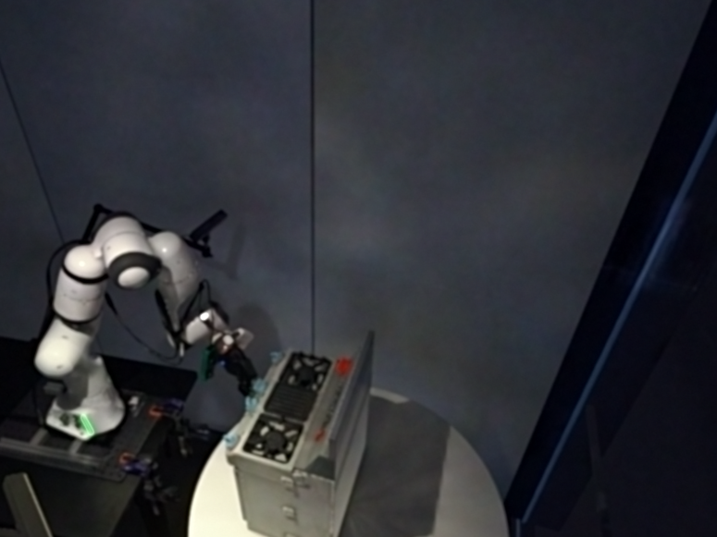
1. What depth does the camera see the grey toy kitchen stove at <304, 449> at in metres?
1.25 m
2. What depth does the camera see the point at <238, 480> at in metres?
1.30 m
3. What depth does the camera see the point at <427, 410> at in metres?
1.82 m
